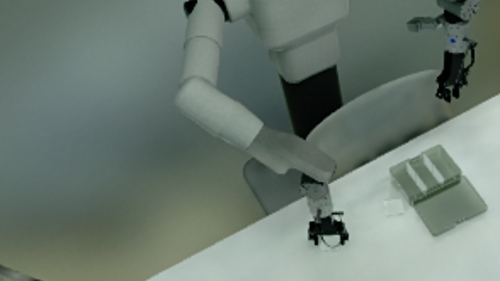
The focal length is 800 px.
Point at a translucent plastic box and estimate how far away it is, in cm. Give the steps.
Location: (449, 206)
Endpoints: (413, 208), (462, 171)
Size in pixels = √((462 − 413)² + (208 − 171)²) = 61 px
True size ≈ 16.5 cm
Distance = focal length × true size ÷ size in pixels = 800 × 16.5 ÷ 61 = 216.4 cm
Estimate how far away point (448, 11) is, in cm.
179.7
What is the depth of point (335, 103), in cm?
233.9
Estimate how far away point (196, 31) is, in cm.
186.9
